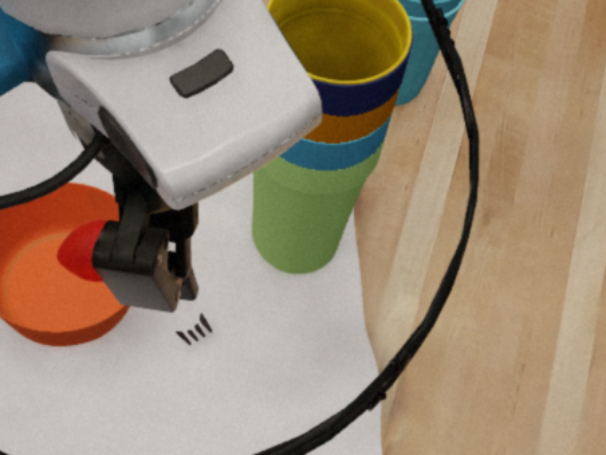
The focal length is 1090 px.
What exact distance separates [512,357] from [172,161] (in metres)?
0.495

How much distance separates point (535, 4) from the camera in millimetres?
993

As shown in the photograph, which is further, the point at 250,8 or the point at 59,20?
the point at 250,8

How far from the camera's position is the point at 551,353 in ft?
2.635

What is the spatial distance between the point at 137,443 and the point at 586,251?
37.8cm

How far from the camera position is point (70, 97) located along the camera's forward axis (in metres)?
0.382

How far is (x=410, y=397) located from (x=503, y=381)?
7.0cm

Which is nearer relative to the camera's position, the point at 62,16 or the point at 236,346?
the point at 62,16

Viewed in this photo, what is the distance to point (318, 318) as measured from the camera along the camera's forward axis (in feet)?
2.605

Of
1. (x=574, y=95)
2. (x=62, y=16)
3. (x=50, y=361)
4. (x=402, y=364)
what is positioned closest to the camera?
(x=62, y=16)

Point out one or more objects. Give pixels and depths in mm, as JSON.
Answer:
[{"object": "orange cup", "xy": [331, 132], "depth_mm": 648}, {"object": "dark blue cup", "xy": [350, 104], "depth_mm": 628}]

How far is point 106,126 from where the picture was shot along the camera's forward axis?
374mm

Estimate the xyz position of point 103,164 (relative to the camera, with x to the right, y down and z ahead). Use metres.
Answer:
(-0.082, -0.026, 0.449)

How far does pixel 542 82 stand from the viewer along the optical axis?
3.096ft

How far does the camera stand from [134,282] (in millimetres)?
461

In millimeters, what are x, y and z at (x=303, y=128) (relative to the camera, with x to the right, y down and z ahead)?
(0, -34, 374)

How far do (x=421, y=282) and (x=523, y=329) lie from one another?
82mm

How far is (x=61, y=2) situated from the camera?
13.56 inches
